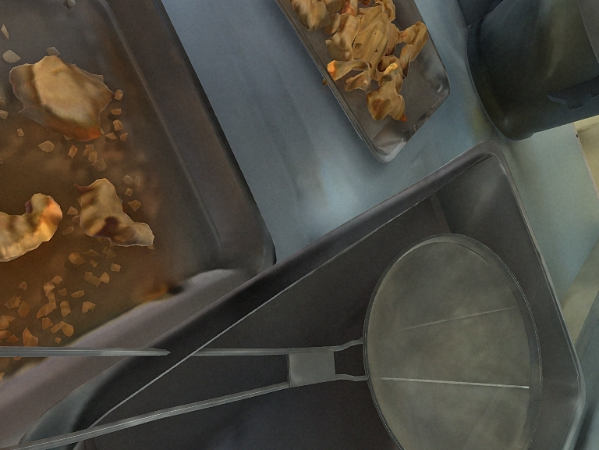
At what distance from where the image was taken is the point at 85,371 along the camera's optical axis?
23.2 centimetres

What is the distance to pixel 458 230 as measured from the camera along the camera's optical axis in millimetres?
525

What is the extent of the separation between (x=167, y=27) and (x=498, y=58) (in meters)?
0.552

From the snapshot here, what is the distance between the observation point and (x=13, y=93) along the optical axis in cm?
26.1

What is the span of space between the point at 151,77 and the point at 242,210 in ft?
0.406

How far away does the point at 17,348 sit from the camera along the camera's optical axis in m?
0.154

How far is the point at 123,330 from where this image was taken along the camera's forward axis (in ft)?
0.851

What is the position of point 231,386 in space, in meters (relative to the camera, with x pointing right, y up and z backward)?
(-0.052, -0.124, -0.311)

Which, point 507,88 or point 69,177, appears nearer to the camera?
point 69,177

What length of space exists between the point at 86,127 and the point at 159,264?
0.106 m

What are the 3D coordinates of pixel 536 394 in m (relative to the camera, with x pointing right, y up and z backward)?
(0.255, -0.182, -0.436)

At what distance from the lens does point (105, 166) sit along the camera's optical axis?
0.937 ft

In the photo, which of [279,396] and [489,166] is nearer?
[279,396]

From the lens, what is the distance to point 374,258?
1.451ft

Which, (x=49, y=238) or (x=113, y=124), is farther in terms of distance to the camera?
(x=113, y=124)

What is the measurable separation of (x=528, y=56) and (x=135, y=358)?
67.0cm

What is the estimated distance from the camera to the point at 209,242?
1.069 feet
